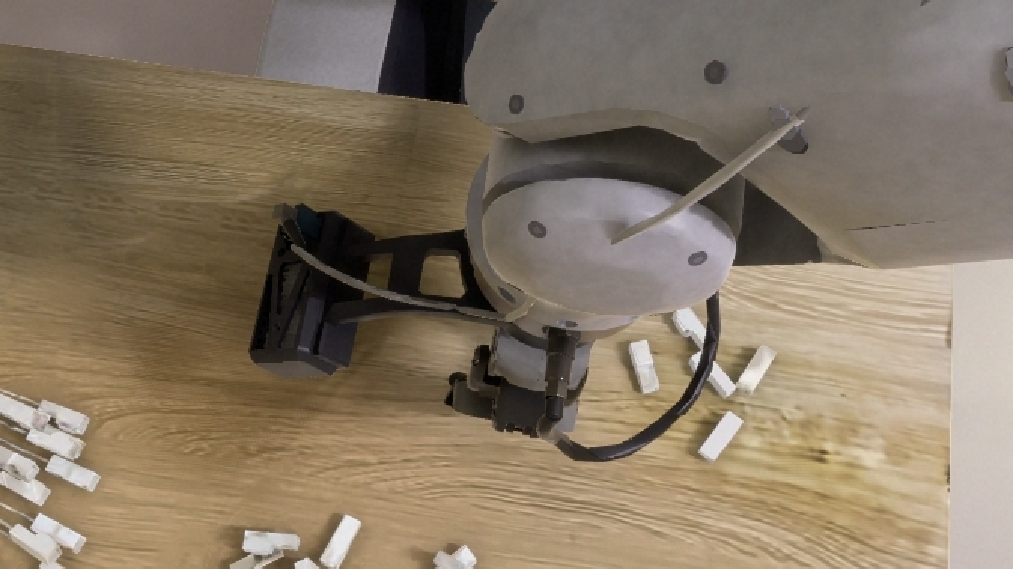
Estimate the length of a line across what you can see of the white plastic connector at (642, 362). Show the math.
True span ≈ 2.7 cm
Edge pixels: (636, 341), (651, 391)
Span in the image = √((651 − 636)² + (391 − 341)²) = 52 px
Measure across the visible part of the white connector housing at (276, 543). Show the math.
True span ≈ 2.7 cm
Edge pixels: (244, 543), (299, 543)
Span in the image = 299 − 244 = 55 px
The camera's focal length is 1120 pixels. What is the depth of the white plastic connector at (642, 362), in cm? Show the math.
Depth = focal length × true span ÷ span in the image = 1120 × 2.7 ÷ 52 = 58.2 cm
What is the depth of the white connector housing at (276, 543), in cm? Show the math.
Depth = focal length × true span ÷ span in the image = 1120 × 2.7 ÷ 55 = 55.0 cm
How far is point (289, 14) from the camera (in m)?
1.179
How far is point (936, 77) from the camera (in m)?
0.218
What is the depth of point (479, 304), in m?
0.422
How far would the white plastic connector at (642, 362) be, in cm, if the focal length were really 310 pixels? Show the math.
Depth = focal length × true span ÷ span in the image = 310 × 2.7 ÷ 52 = 16.1 cm
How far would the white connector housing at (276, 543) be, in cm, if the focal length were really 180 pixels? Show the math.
Depth = focal length × true span ÷ span in the image = 180 × 2.7 ÷ 55 = 8.8 cm
